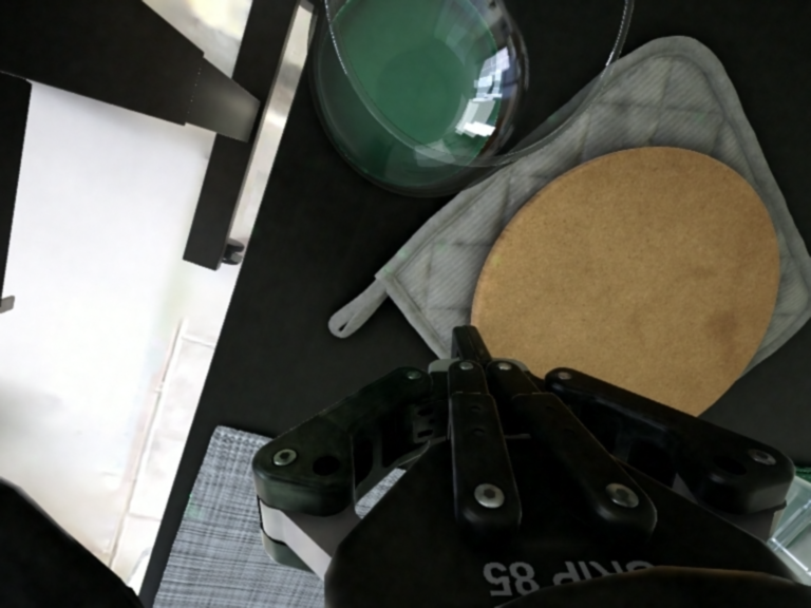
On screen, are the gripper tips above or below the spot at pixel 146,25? Below.
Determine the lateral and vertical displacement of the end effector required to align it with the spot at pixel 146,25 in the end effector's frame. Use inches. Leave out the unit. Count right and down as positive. (-9.7, -7.8)
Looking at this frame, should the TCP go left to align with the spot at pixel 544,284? No.
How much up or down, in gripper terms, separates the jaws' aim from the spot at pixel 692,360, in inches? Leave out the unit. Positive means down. 1.3
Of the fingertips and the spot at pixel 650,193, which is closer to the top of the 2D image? The spot at pixel 650,193.
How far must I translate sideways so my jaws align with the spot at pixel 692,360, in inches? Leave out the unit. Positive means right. 5.9
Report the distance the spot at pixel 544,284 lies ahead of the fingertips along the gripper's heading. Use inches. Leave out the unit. 1.5
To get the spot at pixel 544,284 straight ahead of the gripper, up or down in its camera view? up
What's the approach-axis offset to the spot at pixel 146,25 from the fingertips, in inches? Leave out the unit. 9.2
